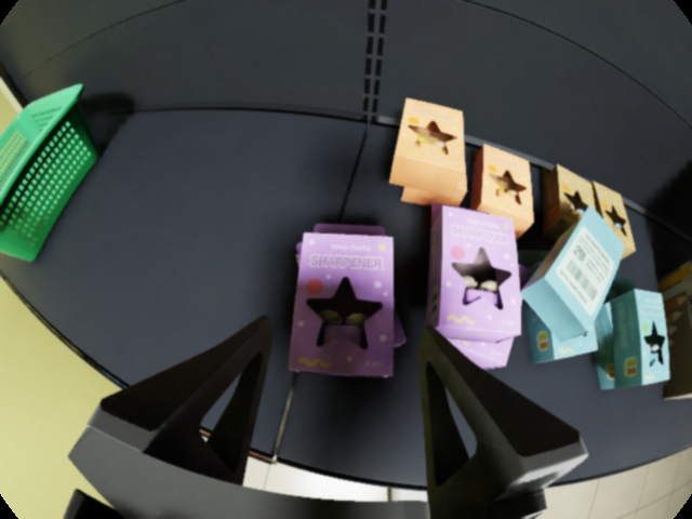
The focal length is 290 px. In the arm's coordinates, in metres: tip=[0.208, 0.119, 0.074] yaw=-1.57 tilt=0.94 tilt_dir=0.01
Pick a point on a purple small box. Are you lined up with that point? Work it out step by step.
Purple small box: at (359, 317)
Where the gripper would land if lowered straight down: (346, 340)
Offset right in the picture ≈ 0.005 m
Offset up in the picture ≈ 0.013 m
Picture right, in the arm's axes = (cos(yaw), sin(yaw)) = (cos(-1.57), sin(-1.57)) = (0.001, -1.000)
Picture up, in the arm's axes = (-sin(yaw), cos(yaw)) = (1.000, 0.001)
Move = offset right × picture right + offset up × picture up = 0.005 × (0.001, -1.000) + 0.013 × (1.000, 0.001) = (0.013, -0.005) m
Goal = tip + move = (0.208, 0.119) + (0.013, -0.005) = (0.221, 0.114) m
Distance to move = √(0.013² + (-0.005)²) = 0.014 m
Lined up (within 0.02 m)? 0.014 < 0.02, so yes
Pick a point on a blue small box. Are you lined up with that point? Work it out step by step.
Blue small box: at (630, 327)
Where the gripper would land if lowered straight down: (346, 340)
Offset right in the picture ≈ 0.222 m
Offset up in the picture ≈ 0.006 m
Picture right, in the arm's axes = (cos(yaw), sin(yaw)) = (cos(-1.57), sin(-1.57)) = (0.001, -1.000)
Picture up, in the arm's axes = (-sin(yaw), cos(yaw)) = (1.000, 0.001)
Move = offset right × picture right + offset up × picture up = 0.222 × (0.001, -1.000) + 0.006 × (1.000, 0.001) = (0.006, -0.222) m
Goal = tip + move = (0.208, 0.119) + (0.006, -0.222) = (0.214, -0.103) m
Distance to move = √(0.006² + (-0.222)²) = 0.222 m
Lined up (within 0.02 m)? 0.222 ≥ 0.02, so no
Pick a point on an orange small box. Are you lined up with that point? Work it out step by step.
Orange small box: at (429, 138)
Where the gripper would land if lowered straight down: (346, 340)
Offset right in the picture ≈ 0.063 m
Offset up in the picture ≈ 0.182 m
Picture right, in the arm's axes = (cos(yaw), sin(yaw)) = (cos(-1.57), sin(-1.57)) = (0.001, -1.000)
Picture up, in the arm's axes = (-sin(yaw), cos(yaw)) = (1.000, 0.001)
Move = offset right × picture right + offset up × picture up = 0.063 × (0.001, -1.000) + 0.182 × (1.000, 0.001) = (0.182, -0.063) m
Goal = tip + move = (0.208, 0.119) + (0.182, -0.063) = (0.390, 0.056) m
Distance to move = √(0.182² + (-0.063)²) = 0.193 m
Lined up (within 0.02 m)? 0.193 ≥ 0.02, so no
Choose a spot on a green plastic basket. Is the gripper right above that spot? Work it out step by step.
Green plastic basket: at (32, 190)
Where the gripper would land if lowered straight down: (346, 340)
Offset right in the picture ≈ -0.382 m
Offset up in the picture ≈ 0.106 m
Picture right, in the arm's axes = (cos(yaw), sin(yaw)) = (cos(-1.57), sin(-1.57)) = (0.001, -1.000)
Picture up, in the arm's axes = (-sin(yaw), cos(yaw)) = (1.000, 0.001)
Move = offset right × picture right + offset up × picture up = -0.382 × (0.001, -1.000) + 0.106 × (1.000, 0.001) = (0.106, 0.382) m
Goal = tip + move = (0.208, 0.119) + (0.106, 0.382) = (0.314, 0.501) m
Distance to move = √(0.106² + 0.382²) = 0.396 m
Lined up (within 0.02 m)? 0.396 ≥ 0.02, so no
